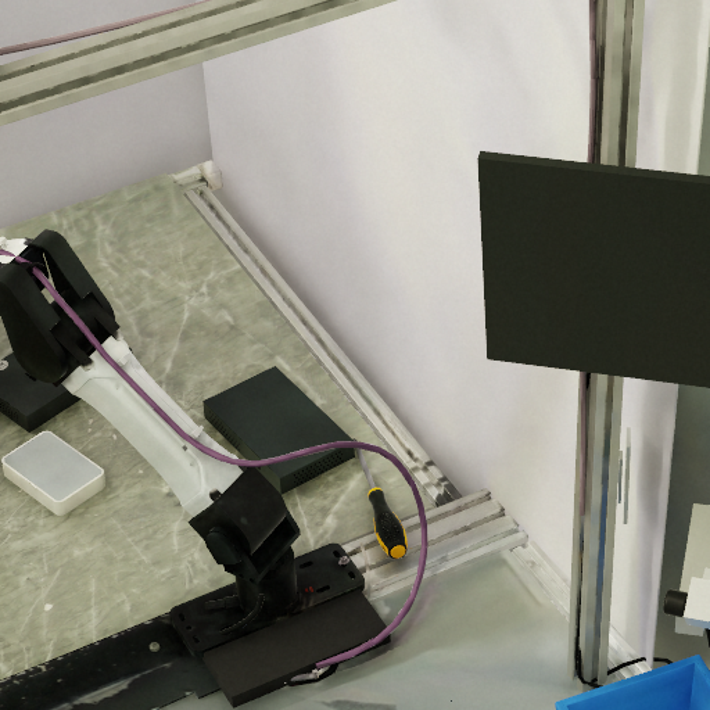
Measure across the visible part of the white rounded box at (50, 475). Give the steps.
Actual span: about 7.4 cm
Edge pixels: (34, 498), (72, 447)
Apparent span = sqrt((72 - 34)^2 + (498 - 447)^2) = 64 px
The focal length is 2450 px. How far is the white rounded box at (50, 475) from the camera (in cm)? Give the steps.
Depth = focal length * actual span / apparent span = 2450 * 7.4 / 64 = 283.3 cm
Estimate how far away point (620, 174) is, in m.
1.936
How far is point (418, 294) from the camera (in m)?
2.698
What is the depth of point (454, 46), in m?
2.404
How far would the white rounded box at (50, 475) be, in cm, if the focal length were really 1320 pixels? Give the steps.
Depth = focal length * actual span / apparent span = 1320 * 7.4 / 64 = 152.6 cm
